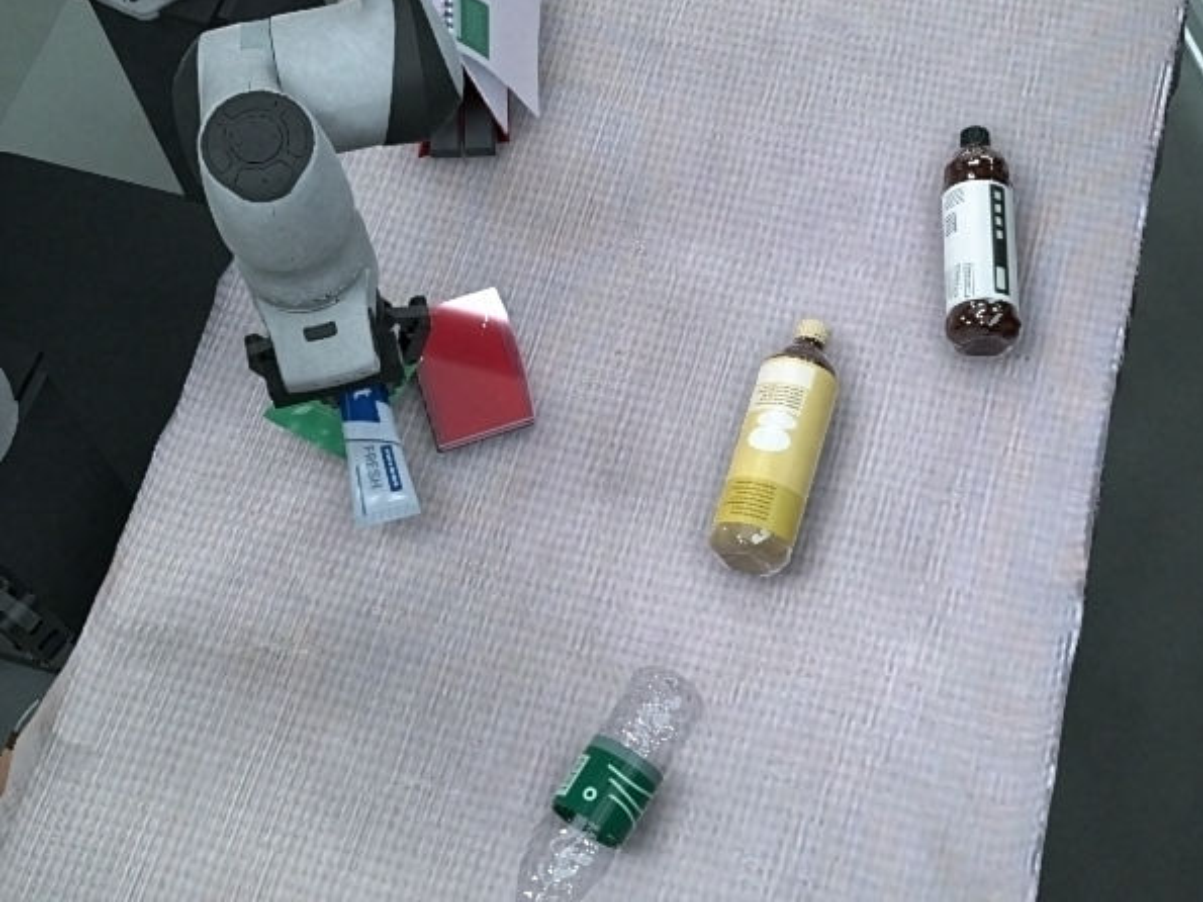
From this photo, how wide is the dark brown bottle at (989, 263), in meters?
Answer:
0.06
What distance is the dark brown bottle at (989, 263) from the camera at, in meters?
Answer:
1.64
Next: overall length of the dark brown bottle at (989, 263). In meters, please.
Answer:
0.18
